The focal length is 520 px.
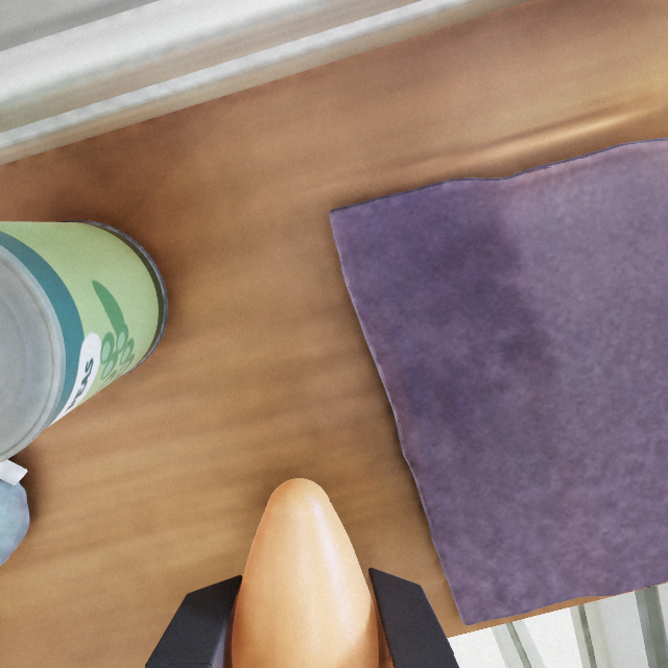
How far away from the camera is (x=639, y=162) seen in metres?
0.126

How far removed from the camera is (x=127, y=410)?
0.148m

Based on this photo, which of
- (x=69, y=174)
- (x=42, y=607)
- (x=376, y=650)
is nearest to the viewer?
(x=376, y=650)

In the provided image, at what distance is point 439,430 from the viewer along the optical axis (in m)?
0.142

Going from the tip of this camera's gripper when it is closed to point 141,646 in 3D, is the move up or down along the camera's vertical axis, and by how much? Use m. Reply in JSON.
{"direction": "down", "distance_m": 0.029}

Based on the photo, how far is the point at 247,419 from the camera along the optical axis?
0.148 meters

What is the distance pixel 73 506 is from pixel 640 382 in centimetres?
16.3

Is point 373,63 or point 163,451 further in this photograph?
point 163,451

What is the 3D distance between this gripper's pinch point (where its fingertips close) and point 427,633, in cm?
3.6

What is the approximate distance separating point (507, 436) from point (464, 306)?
39mm

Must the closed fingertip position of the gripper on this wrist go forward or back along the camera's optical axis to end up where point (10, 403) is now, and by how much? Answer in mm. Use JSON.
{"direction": "back", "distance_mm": 43}

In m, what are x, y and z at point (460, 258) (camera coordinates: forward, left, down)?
(0.133, -0.032, -0.019)

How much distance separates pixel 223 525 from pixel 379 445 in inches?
2.06

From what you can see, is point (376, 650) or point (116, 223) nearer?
point (376, 650)

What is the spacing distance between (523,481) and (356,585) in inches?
2.34

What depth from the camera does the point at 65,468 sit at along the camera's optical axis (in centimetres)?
15.1

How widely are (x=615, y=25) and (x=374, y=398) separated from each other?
0.364 ft

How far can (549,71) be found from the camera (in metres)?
0.129

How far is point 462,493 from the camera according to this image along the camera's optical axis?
0.146 meters

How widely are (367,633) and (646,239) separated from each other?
0.114 metres

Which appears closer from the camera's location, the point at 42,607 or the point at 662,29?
the point at 662,29

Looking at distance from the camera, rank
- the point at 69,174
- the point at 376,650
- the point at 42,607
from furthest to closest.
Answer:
the point at 42,607 > the point at 69,174 > the point at 376,650

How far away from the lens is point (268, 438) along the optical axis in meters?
0.149

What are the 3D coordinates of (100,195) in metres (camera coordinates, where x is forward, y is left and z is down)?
(0.136, 0.061, -0.036)

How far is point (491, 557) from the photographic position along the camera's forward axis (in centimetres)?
15.0

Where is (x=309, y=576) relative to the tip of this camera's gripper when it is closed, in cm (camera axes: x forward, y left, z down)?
(-2.4, -0.1, -1.9)

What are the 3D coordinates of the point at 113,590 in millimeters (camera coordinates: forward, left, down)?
(159, 67, 78)
